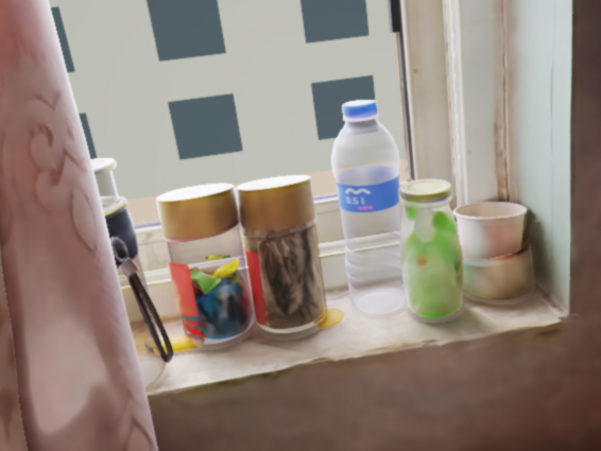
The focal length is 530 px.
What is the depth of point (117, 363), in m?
0.355
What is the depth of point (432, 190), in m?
0.500
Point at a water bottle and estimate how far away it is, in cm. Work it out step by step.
Position in the image: (370, 201)
Edge pixels: (362, 99), (373, 313)
Span in the image = √((373 - 362)² + (313 - 99)²) = 214 px
Actual span ≈ 21.4 cm
Distance = focal length · actual span / span in the image = 530 · 21.4 / 214 = 53.0 cm
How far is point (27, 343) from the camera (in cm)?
33.2
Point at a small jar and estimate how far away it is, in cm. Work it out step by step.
Position in the image: (431, 262)
Edge pixels: (430, 179), (432, 317)
Span in the image = √((432 - 430)² + (317 - 179)²) = 138 px
Actual span ≈ 13.4 cm
Distance = focal length · actual span / span in the image = 530 · 13.4 / 138 = 51.5 cm
